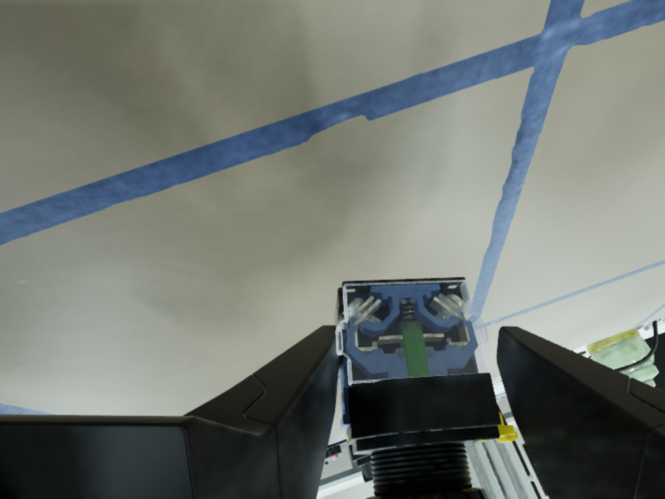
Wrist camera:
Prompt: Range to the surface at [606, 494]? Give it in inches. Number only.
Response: 2.5

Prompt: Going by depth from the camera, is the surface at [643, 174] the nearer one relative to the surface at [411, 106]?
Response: No.

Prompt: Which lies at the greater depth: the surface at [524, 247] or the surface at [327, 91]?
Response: surface at [524, 247]

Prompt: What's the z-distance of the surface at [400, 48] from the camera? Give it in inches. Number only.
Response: 4.0

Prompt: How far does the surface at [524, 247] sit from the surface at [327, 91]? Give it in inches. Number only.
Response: 6.1

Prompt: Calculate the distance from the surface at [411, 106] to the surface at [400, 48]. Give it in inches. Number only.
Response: 0.8

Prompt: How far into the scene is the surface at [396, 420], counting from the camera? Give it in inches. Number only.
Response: 3.4

